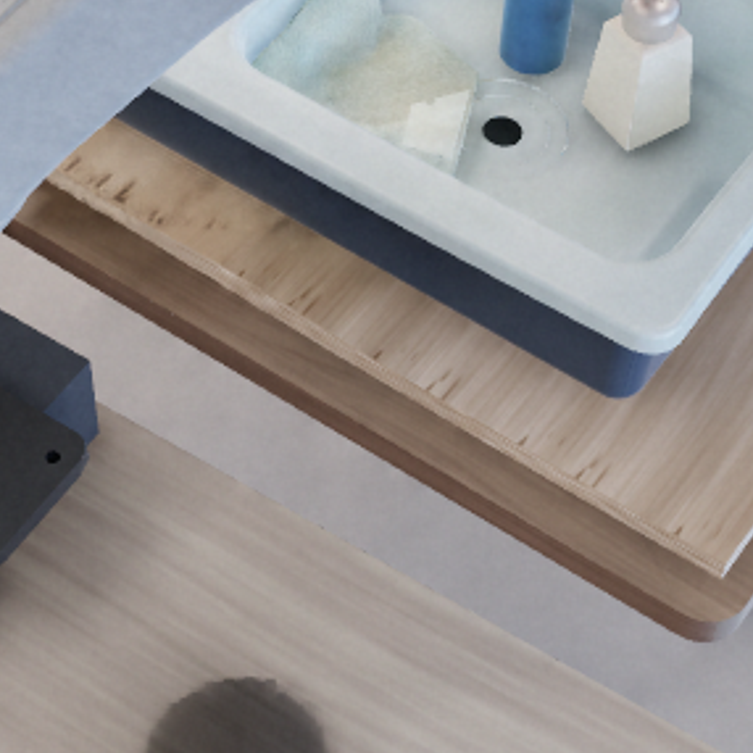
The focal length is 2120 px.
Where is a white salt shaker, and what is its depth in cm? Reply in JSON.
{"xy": [659, 72], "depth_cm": 92.6}
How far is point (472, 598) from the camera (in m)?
1.653
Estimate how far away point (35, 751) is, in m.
0.844
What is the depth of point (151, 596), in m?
0.886
